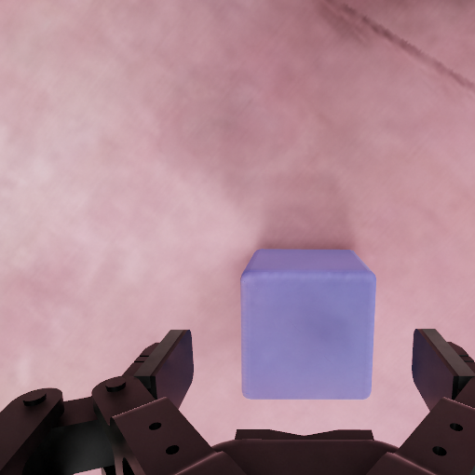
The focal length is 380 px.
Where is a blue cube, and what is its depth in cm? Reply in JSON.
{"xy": [332, 318], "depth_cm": 19.4}
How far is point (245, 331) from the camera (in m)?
0.195
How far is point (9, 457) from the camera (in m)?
0.078
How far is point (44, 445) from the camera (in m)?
0.094
